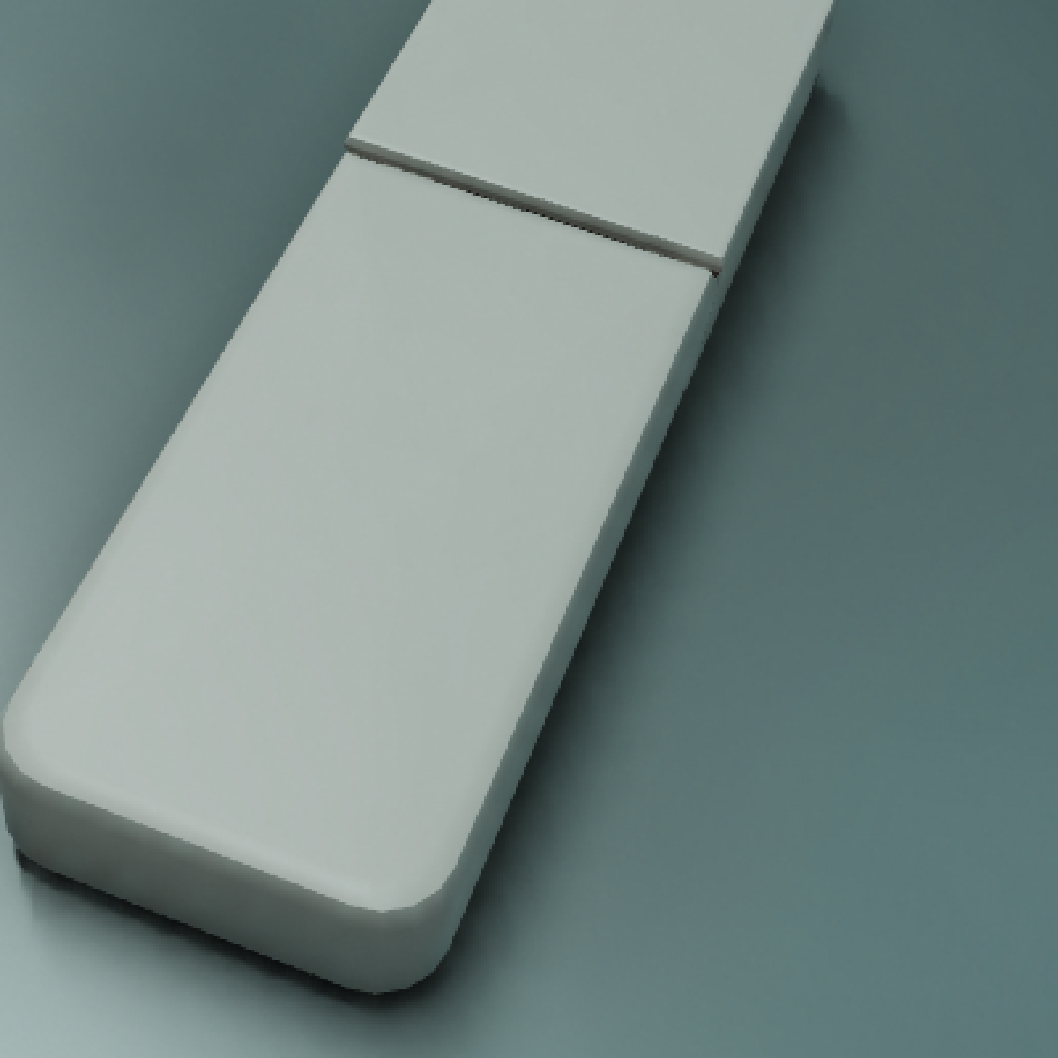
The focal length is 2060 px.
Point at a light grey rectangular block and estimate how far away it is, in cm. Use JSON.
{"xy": [374, 638], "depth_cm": 18.8}
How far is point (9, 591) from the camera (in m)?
0.210
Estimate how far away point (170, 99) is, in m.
0.255
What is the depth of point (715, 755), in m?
0.205
